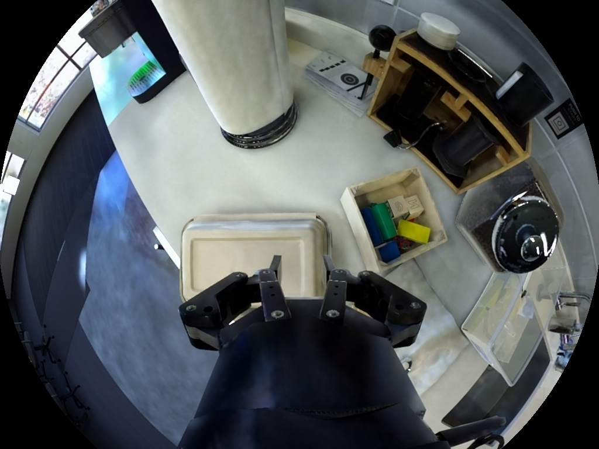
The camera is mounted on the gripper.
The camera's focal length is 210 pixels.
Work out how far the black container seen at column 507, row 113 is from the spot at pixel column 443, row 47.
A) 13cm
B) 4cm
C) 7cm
A)
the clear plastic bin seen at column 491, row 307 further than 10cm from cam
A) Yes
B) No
A)
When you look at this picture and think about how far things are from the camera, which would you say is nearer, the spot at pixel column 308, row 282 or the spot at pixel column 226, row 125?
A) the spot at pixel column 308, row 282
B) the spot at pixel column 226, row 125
A)
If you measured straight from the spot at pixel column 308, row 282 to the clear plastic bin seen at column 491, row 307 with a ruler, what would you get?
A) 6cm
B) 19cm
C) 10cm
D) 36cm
D)
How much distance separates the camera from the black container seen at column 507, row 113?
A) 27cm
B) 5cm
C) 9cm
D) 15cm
D)
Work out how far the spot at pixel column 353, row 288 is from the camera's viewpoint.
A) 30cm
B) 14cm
B)
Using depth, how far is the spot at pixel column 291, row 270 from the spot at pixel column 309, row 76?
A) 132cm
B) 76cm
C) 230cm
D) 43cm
D)
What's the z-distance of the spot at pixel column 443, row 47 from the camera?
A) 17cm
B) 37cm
A)
